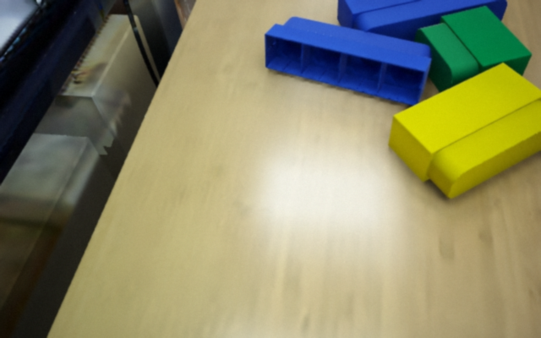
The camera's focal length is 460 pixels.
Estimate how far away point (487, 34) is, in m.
0.34
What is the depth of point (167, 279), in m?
0.28
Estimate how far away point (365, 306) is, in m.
0.26
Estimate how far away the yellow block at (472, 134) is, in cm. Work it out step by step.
True span ≈ 6.5 cm
Opposite edges: (449, 88), (493, 176)
Span in pixels = sqrt((493 - 449)^2 + (176 - 88)^2) = 98 px
Depth = focal length * true span / span in pixels = 460 * 6.5 / 98 = 30.5 cm
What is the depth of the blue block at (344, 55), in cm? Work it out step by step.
True span ≈ 13.0 cm
Opposite edges: (264, 36), (426, 76)
Span in pixels = sqrt((426 - 264)^2 + (76 - 36)^2) = 167 px
Depth = focal length * true span / span in pixels = 460 * 13.0 / 167 = 35.8 cm
